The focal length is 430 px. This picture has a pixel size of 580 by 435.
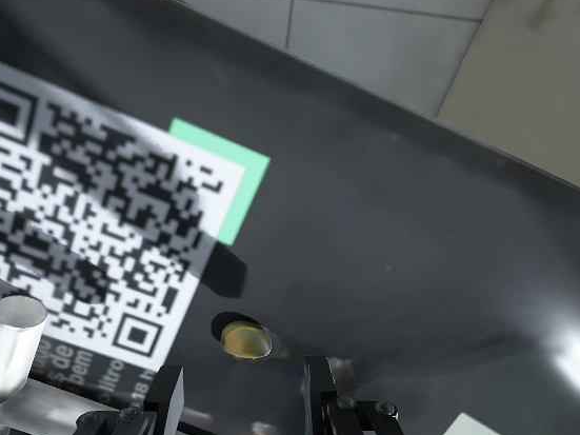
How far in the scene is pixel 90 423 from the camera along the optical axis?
0.109 meters

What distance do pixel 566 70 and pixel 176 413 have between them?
0.527 m

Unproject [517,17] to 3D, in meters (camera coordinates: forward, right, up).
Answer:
(0.618, 0.315, 0.278)

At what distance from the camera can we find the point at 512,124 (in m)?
0.546

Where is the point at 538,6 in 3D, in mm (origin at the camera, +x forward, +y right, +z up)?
(572, 318, 270)

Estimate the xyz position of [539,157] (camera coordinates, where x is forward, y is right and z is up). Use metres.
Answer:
(0.474, 0.265, 0.064)

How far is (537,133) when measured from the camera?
19.35 inches

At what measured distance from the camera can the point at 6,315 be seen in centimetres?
15.6

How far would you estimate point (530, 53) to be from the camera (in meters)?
0.557

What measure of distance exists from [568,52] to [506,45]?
15.1 cm

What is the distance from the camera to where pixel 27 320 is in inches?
6.30

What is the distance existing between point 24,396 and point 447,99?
0.770 m

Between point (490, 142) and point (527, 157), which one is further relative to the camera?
point (490, 142)

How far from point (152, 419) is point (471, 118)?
25.85 inches

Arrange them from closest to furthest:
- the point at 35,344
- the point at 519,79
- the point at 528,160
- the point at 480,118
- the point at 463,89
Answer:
the point at 35,344 → the point at 528,160 → the point at 519,79 → the point at 480,118 → the point at 463,89

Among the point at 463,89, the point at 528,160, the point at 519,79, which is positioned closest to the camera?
the point at 528,160

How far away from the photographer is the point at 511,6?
2.132 feet

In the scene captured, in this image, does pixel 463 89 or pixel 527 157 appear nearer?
pixel 527 157

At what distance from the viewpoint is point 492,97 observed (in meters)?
0.617

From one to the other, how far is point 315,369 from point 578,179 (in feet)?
1.254

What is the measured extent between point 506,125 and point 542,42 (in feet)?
0.338

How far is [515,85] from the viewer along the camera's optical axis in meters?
0.567
